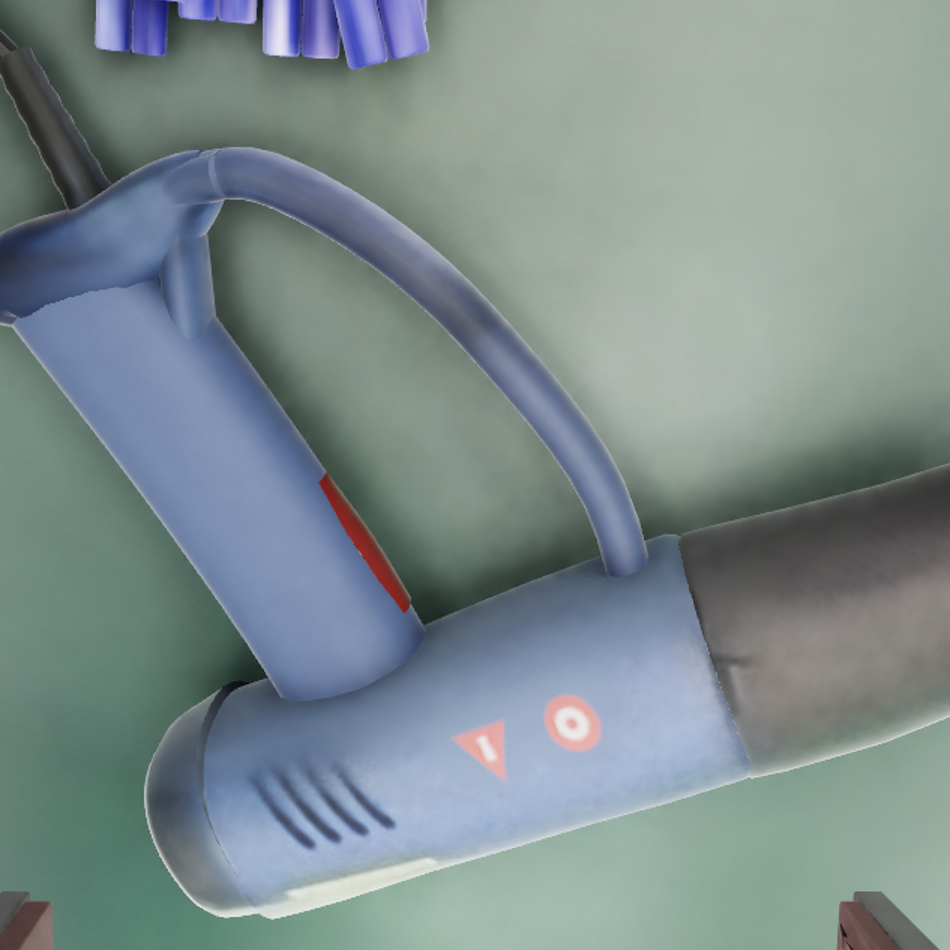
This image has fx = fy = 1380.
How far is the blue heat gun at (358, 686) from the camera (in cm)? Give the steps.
Actual size ≈ 15.2 cm
Opposite edges: (260, 913), (515, 330)
Size in the image = √((515 - 260)² + (913 - 330)²) = 636 px
Distance = focal length × actual size / size in the image = 1380 × 15.2 / 636 = 33.0 cm
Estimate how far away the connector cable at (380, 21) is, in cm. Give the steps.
Actual size ≈ 1.9 cm
Opposite edges: (340, 31), (423, 12)
Size in the image = √((423 - 340)² + (31 - 12)²) = 85 px
Distance = focal length × actual size / size in the image = 1380 × 1.9 / 85 = 30.8 cm
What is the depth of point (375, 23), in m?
0.304
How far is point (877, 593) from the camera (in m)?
0.297
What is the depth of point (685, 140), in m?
0.327
